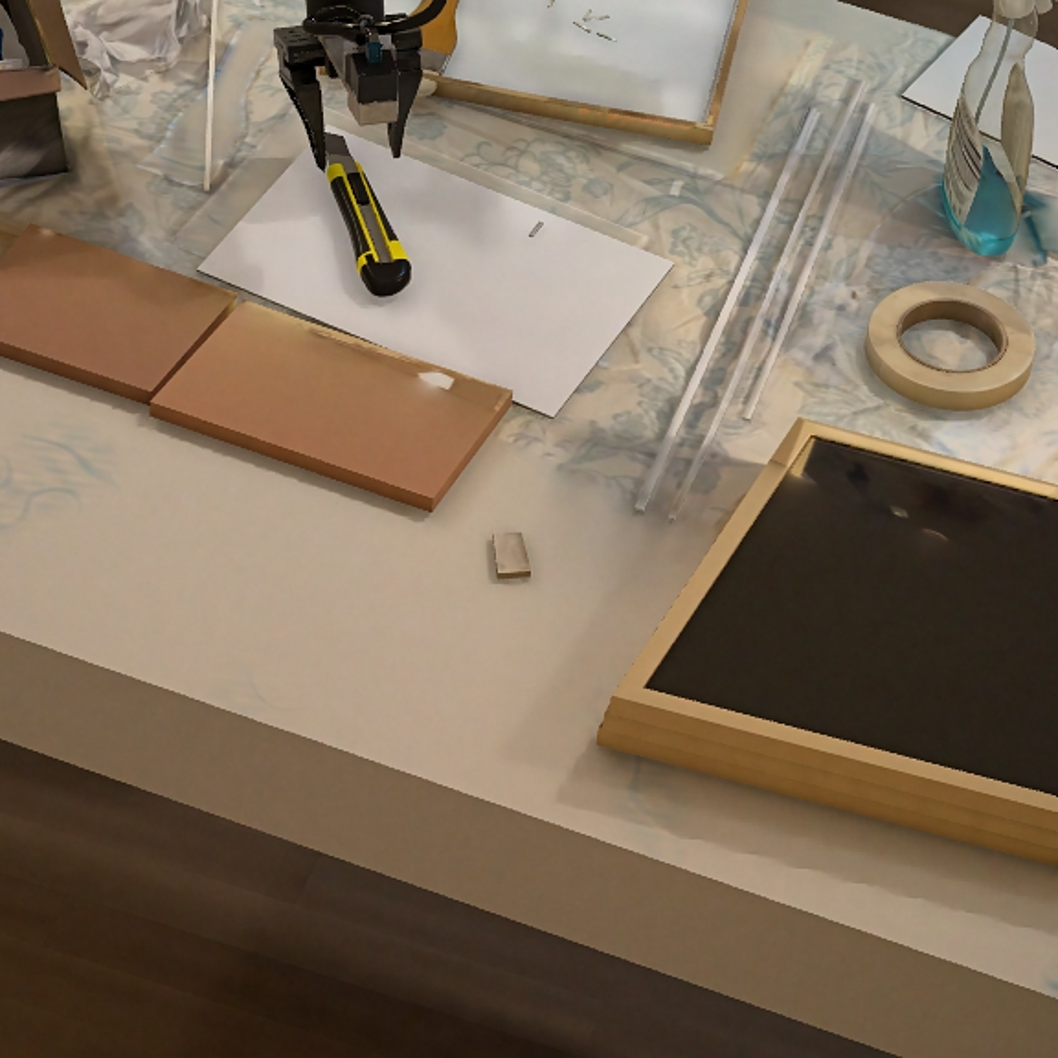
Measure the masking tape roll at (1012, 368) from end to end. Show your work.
Real size ≈ 12.2 cm
Endpoints: (867, 325), (1031, 366)
Size in the image = √((1031 − 867)² + (366 − 325)²) = 169 px
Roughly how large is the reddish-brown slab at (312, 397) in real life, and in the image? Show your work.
Real size ≈ 21.8 cm
Endpoints: (191, 356), (475, 452)
Size in the image = √((475 − 191)² + (452 − 356)²) = 300 px
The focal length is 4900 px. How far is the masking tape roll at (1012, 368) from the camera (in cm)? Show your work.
Depth = focal length × real size / size in the image = 4900 × 12.2 / 169 = 353.7 cm
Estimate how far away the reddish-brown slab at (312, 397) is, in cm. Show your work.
Depth = focal length × real size / size in the image = 4900 × 21.8 / 300 = 356.1 cm
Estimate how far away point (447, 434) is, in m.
3.44
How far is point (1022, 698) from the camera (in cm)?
322.9
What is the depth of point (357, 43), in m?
3.50
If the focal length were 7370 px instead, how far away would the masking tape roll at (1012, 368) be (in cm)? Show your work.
Depth = focal length × real size / size in the image = 7370 × 12.2 / 169 = 532.0 cm
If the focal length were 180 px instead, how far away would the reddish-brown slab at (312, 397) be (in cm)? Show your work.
Depth = focal length × real size / size in the image = 180 × 21.8 / 300 = 13.1 cm
